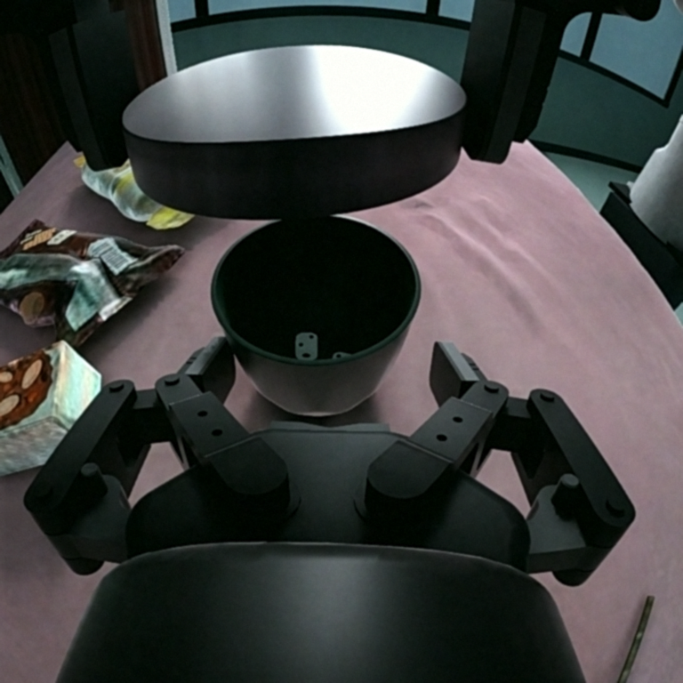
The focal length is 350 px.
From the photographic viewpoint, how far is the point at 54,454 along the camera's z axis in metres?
0.065

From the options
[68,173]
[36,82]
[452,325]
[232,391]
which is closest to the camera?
[232,391]

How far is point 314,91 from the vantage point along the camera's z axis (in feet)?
0.188

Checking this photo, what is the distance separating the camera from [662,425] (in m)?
0.164

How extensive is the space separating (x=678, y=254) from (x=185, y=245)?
0.516 meters

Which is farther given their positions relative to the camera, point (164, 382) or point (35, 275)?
point (35, 275)

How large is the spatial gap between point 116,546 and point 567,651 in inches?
3.12

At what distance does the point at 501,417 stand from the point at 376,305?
0.086 meters

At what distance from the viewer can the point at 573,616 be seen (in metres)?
0.107

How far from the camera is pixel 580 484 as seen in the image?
64mm

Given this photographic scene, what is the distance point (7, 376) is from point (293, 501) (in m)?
0.175

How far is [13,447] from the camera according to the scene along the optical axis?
0.380 ft

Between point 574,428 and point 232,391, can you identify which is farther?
point 232,391

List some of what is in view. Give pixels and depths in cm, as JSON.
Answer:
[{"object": "dish", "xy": [361, 108], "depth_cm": 5.2}, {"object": "white die", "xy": [301, 349], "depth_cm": 17.3}, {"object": "dark cup", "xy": [260, 319], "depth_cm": 17.2}]

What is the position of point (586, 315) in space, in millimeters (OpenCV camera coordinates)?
(180, -19, 216)

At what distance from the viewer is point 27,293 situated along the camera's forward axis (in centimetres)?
17.7

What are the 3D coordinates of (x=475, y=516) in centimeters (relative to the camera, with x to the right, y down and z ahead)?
(2.6, 3.4, 6.0)

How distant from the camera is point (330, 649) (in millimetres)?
19
